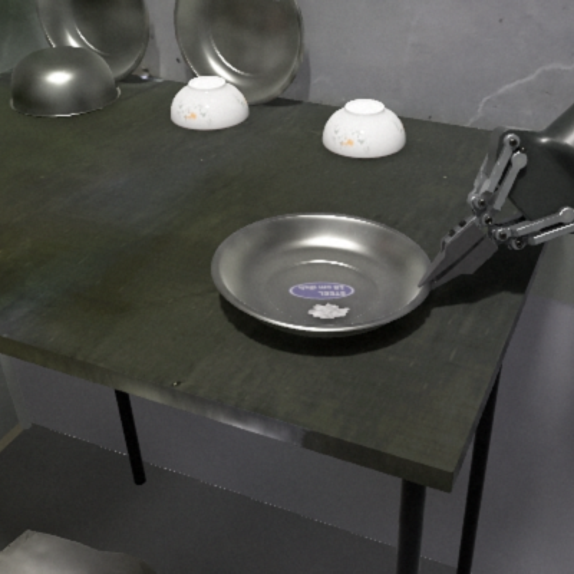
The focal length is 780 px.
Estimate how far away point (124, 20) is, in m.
0.957
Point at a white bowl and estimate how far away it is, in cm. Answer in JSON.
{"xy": [211, 95], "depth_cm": 84.5}
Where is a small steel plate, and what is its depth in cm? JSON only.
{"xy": [289, 289], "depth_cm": 58.4}
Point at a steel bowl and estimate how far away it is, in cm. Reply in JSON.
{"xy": [50, 75], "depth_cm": 86.4}
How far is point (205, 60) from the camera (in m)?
0.927
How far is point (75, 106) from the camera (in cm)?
87.8
